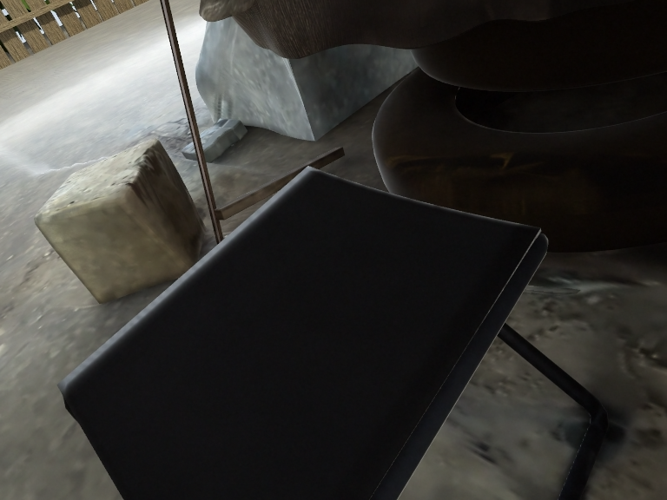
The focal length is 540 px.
Prompt: Find which of the black folding stool located at (361, 377) and the block located at (146, 221) lies farther from the camera.
A) the block
B) the black folding stool
Response: A)

Prompt: Which is at a greater distance from the camera, point (643, 70) or point (333, 312)?
A) point (333, 312)
B) point (643, 70)
Response: B)

Prompt: Compute the depth of point (162, 473) in camera coordinates.
A) 2.5 centimetres
B) 26.4 centimetres
C) 12.1 centimetres
D) 5.5 centimetres
Response: B)

Prompt: Give me the range from the camera to point (188, 382).
A) 9.1 centimetres
B) 30.9 centimetres
C) 16.8 centimetres
Response: B)

Prompt: Distance of point (155, 499) from the lens?
A) 40.6 centimetres
B) 25.3 centimetres
Response: B)

Prompt: Could you estimate how far point (398, 3) is from the camera?
A) 53.0 centimetres
B) 91.7 centimetres
C) 158.7 centimetres
Response: A)

